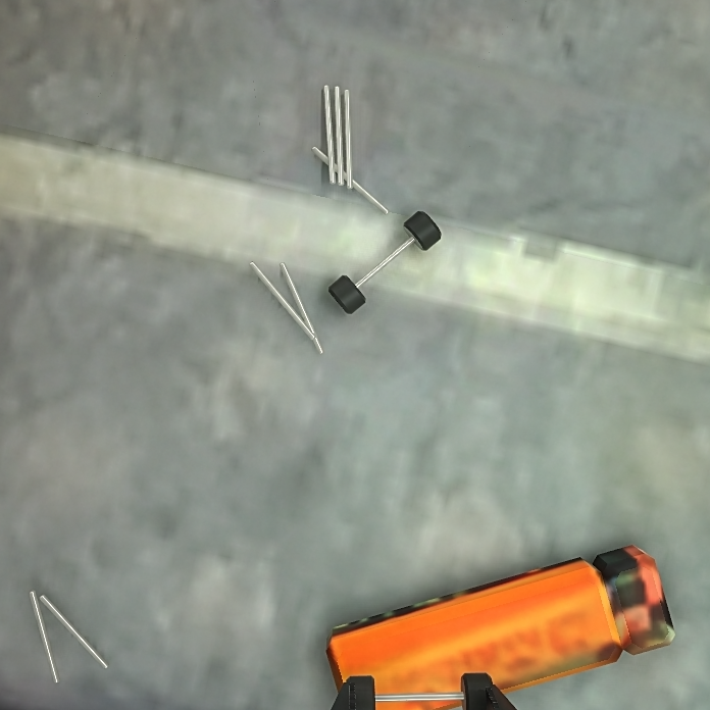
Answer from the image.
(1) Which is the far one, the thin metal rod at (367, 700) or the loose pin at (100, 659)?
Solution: loose pin
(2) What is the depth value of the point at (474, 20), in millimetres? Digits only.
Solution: 199
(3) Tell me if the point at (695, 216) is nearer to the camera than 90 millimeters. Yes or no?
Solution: no
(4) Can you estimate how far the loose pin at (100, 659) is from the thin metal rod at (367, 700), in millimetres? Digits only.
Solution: 78
